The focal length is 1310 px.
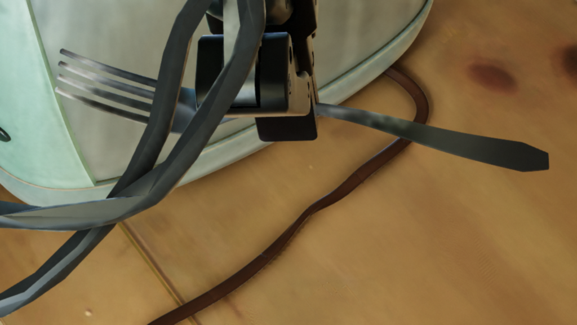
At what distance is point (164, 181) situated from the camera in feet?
0.925

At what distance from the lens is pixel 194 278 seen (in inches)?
26.38

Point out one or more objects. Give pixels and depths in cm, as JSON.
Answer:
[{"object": "power cord", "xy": [167, 320], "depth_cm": 65.1}, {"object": "fork", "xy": [502, 149], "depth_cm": 48.7}]

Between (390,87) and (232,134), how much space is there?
4.59 inches

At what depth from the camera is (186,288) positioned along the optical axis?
0.667 meters

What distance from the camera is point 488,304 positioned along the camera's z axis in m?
0.673

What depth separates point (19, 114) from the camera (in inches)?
24.20

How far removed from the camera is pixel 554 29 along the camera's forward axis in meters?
0.777

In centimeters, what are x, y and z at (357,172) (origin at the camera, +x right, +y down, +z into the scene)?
(3.7, 0.5, 70.5)

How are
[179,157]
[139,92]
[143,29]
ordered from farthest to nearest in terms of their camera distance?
1. [143,29]
2. [139,92]
3. [179,157]

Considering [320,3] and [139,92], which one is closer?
[139,92]

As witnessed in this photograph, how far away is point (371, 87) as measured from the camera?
0.745 metres

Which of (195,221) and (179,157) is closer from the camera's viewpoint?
(179,157)

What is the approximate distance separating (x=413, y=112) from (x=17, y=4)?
0.839ft

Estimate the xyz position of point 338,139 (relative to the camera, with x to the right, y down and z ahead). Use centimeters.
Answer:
(2.8, -1.3, 72.4)

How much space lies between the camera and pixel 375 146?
0.723 metres

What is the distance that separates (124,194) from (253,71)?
0.100 meters

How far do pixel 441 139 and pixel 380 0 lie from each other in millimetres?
207
